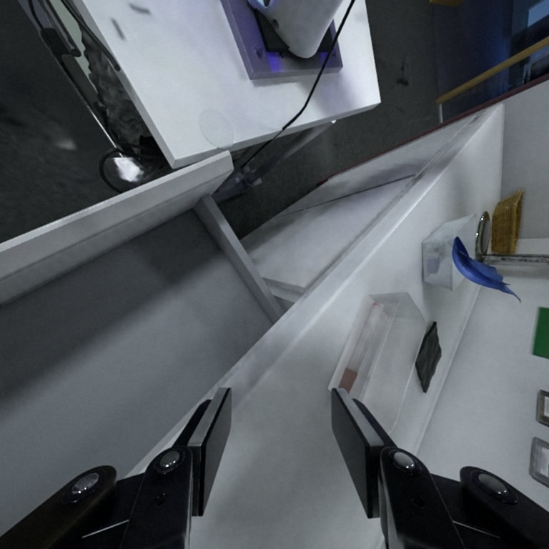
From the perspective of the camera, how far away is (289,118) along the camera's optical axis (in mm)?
327

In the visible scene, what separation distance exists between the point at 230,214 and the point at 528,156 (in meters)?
1.279

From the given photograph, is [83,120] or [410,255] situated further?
[83,120]

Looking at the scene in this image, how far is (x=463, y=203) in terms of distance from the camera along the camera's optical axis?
0.486 meters

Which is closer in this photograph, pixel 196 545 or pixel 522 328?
pixel 196 545

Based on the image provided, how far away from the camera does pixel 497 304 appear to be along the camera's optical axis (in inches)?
25.28

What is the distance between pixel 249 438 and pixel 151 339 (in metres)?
0.211

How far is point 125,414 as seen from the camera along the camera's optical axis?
26.9cm

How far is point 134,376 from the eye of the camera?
0.888 ft

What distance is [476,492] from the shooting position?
4.3 cm

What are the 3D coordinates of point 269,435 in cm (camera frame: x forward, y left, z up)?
(18.1, 0.6, -16.6)

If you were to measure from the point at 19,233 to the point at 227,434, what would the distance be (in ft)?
3.504

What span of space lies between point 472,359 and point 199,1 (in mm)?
1009

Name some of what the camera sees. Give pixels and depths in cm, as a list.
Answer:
- clear plastic container [387, 354]: 27.7 cm
- blue cloth [475, 268]: 30.1 cm
- black cloth [432, 347]: 42.9 cm
- brown wicker basket [500, 221]: 71.1 cm

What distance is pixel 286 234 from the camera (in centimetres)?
57.7

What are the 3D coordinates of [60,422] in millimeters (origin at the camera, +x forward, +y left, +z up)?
(232, 283, -196)

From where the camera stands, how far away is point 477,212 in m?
0.589

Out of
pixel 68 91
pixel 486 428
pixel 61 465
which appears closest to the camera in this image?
pixel 61 465
